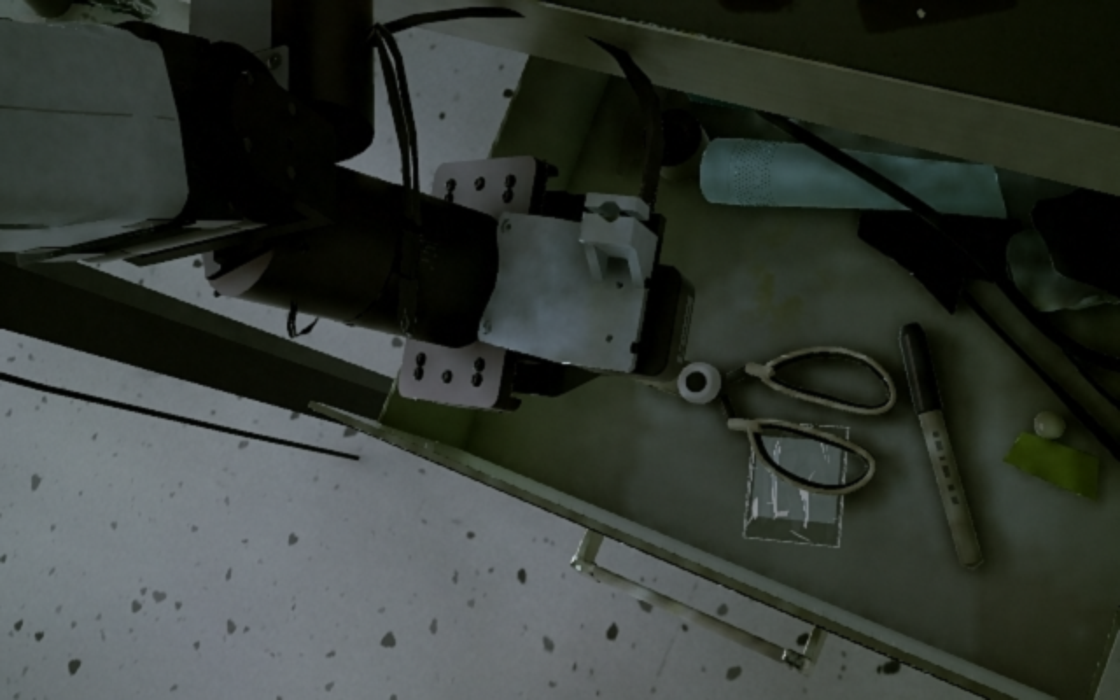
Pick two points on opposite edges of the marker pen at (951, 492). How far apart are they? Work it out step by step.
Real span ≈ 8.2 cm
Edge pixels: (929, 411), (973, 568)
Span in pixels = √((973 − 929)² + (568 − 411)²) = 163 px
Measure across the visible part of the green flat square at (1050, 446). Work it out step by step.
Real span ≈ 4.0 cm
Edge pixels: (1022, 433), (1098, 469)
Span in pixels = √((1098 − 1022)² + (469 − 433)²) = 84 px
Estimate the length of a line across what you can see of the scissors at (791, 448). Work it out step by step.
Real span ≈ 3.1 cm
Edge pixels: (780, 479), (800, 425)
Span in pixels = √((800 − 780)² + (479 − 425)²) = 58 px
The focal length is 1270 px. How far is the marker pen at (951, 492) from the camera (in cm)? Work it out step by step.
Depth = focal length × real span ÷ span in pixels = 1270 × 8.2 ÷ 163 = 63.9 cm
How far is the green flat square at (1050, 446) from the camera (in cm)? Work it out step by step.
Depth = focal length × real span ÷ span in pixels = 1270 × 4.0 ÷ 84 = 60.5 cm
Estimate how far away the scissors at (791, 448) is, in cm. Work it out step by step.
Depth = focal length × real span ÷ span in pixels = 1270 × 3.1 ÷ 58 = 67.9 cm
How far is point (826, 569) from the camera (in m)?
0.677
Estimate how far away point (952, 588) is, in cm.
65.1
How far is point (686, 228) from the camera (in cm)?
74.8
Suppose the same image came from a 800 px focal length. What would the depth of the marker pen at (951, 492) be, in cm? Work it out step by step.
Depth = focal length × real span ÷ span in pixels = 800 × 8.2 ÷ 163 = 40.2 cm
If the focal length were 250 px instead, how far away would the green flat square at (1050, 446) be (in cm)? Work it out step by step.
Depth = focal length × real span ÷ span in pixels = 250 × 4.0 ÷ 84 = 11.9 cm
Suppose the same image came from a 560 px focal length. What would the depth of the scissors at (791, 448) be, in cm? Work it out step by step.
Depth = focal length × real span ÷ span in pixels = 560 × 3.1 ÷ 58 = 29.9 cm
